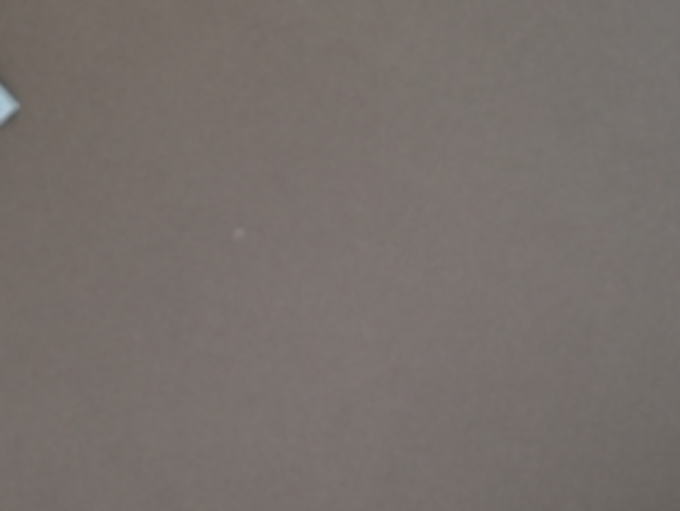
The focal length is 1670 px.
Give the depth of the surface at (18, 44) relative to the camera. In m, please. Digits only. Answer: 0.755
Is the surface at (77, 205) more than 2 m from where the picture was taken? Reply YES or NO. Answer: NO.
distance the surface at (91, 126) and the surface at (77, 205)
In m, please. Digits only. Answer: 0.037
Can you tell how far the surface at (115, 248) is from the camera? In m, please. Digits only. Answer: 0.760
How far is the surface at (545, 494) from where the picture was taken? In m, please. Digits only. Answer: 0.811
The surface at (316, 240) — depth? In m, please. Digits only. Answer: 0.788
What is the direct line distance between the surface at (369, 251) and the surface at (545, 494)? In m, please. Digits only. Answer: 0.145
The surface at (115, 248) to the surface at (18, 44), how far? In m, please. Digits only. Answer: 0.103
